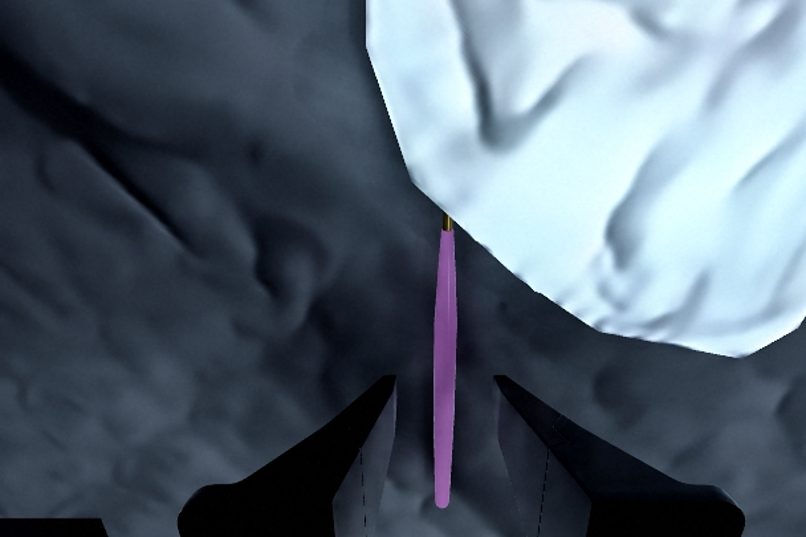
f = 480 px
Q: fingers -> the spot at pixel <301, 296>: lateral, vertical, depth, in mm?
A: left by 48 / up by 28 / forward by 10
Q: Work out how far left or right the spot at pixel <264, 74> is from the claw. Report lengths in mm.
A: left by 52
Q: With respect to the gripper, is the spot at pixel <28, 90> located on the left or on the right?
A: left
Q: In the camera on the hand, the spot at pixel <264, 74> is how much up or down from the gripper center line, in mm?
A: up by 98
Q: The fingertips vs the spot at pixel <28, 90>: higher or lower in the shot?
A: lower
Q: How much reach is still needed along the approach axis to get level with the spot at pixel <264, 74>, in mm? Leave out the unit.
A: 11
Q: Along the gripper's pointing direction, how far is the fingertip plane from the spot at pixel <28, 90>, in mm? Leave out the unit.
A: 8
